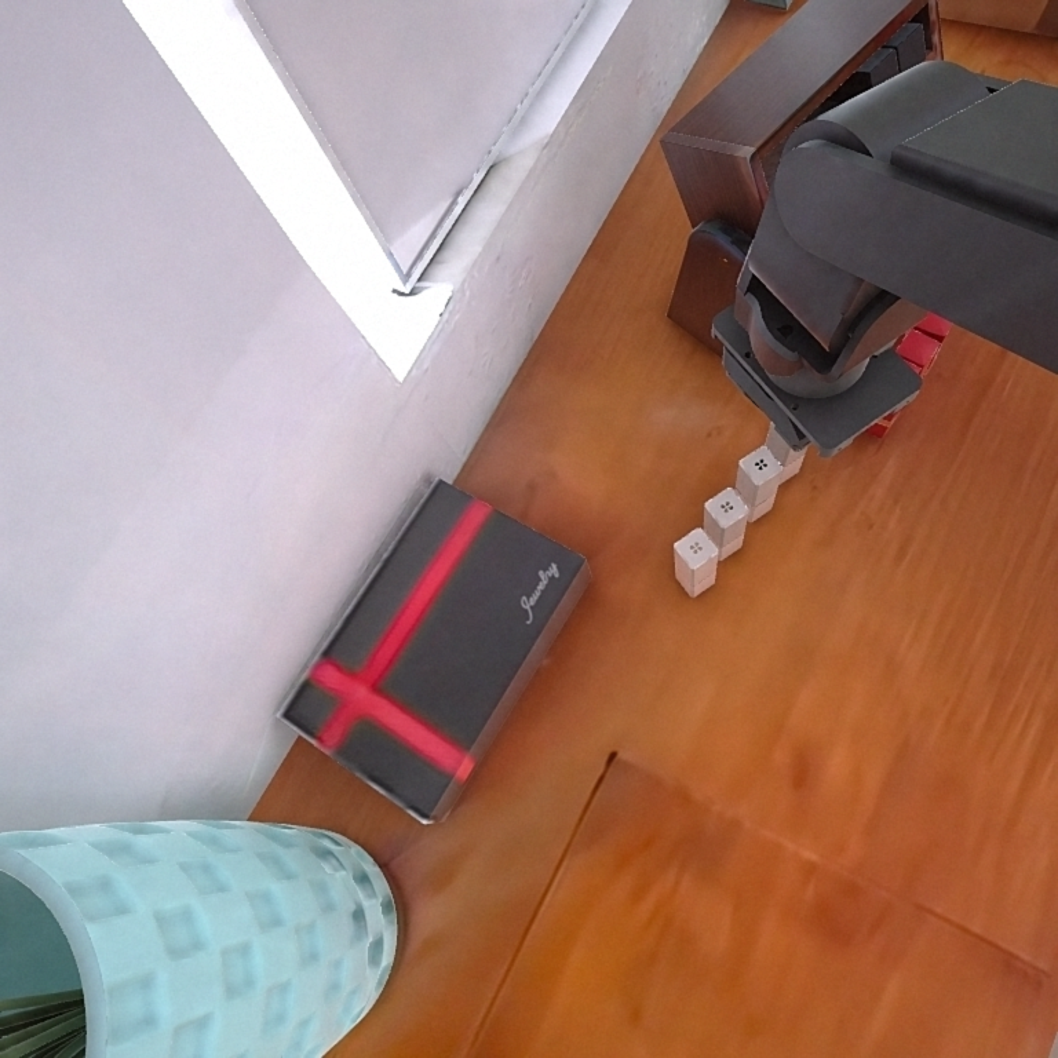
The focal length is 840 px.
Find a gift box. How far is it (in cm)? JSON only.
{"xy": [434, 717], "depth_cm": 56.0}
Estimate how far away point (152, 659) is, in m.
0.45
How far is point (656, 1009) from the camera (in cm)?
53.0
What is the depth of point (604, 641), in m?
0.61
